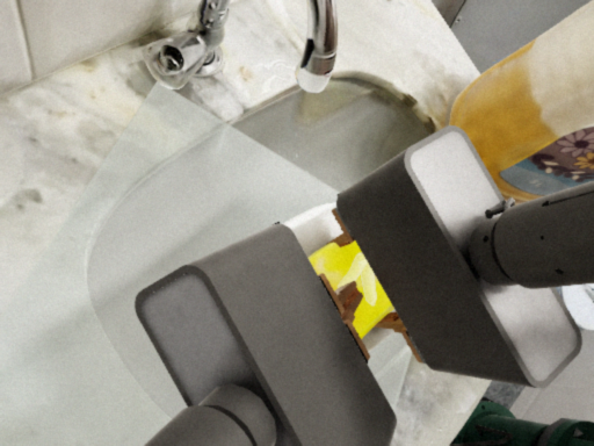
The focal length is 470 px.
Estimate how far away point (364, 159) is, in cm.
68.7
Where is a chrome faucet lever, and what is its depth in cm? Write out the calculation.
Position in the image: (166, 69)
Opposite edges: (154, 76), (197, 33)
Size in the image = √((197 − 154)² + (76 − 33)²) = 61 px
True size ≈ 5.7 cm
Distance = focal length × true size ÷ size in the image = 470 × 5.7 ÷ 61 = 43.9 cm
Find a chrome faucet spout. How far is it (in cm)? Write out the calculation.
Position in the image: (326, 16)
Opposite edges: (305, 43), (337, 48)
Size in the image = √((337 − 305)² + (48 − 43)²) = 32 px
True size ≈ 2.2 cm
Distance = focal length × true size ÷ size in the image = 470 × 2.2 ÷ 32 = 32.3 cm
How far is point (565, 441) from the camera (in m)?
0.536
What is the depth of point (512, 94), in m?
0.495
